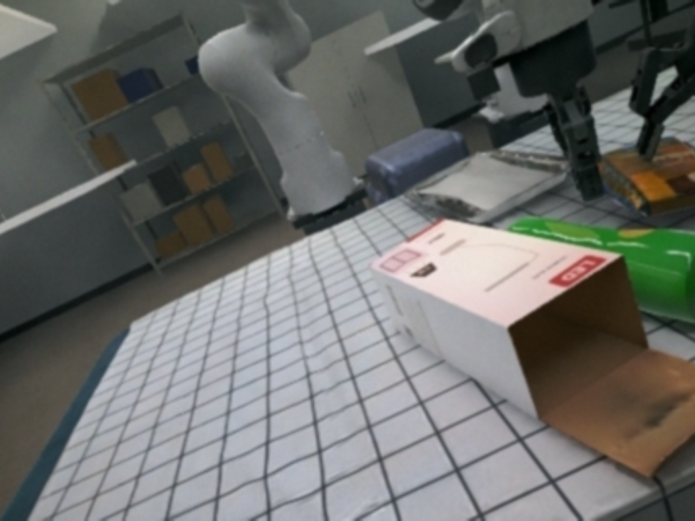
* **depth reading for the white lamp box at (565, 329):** 15.9in
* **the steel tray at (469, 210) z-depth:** 27.9in
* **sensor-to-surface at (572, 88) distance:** 18.1in
